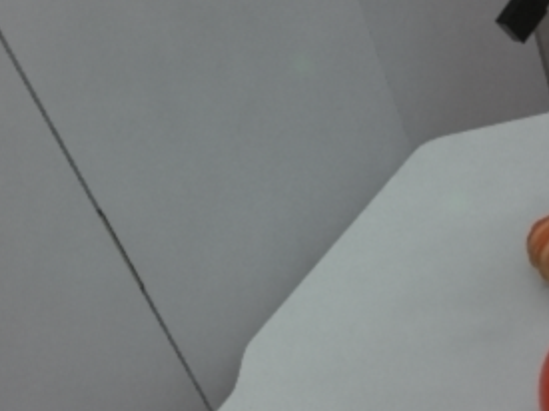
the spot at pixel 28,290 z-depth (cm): 36.9
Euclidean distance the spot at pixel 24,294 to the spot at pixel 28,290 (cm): 0.4
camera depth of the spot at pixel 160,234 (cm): 45.6
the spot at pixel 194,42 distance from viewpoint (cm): 50.9
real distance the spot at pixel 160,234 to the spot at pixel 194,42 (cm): 15.3
